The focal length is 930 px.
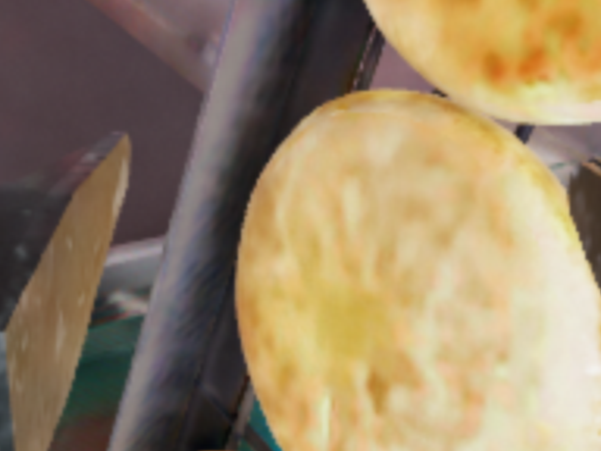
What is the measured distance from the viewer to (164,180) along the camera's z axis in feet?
2.79

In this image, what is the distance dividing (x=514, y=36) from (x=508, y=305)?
58mm

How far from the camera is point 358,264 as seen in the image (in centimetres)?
23.6

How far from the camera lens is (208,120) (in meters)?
0.27

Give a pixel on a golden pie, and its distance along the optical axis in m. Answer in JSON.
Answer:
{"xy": [374, 277], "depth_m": 0.233}

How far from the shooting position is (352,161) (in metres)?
0.23

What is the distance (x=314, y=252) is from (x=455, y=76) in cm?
6.3

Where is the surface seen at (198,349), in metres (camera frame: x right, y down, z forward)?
(-0.036, 0.044, 0.334)

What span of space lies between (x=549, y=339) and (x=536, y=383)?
0.035ft

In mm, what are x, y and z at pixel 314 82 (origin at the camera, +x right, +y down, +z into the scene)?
(4, -43, 278)

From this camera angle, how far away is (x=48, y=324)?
0.09 metres

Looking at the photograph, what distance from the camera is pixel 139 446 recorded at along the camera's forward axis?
0.34 m

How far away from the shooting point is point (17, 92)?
0.91m

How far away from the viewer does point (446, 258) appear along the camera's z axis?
0.711 ft
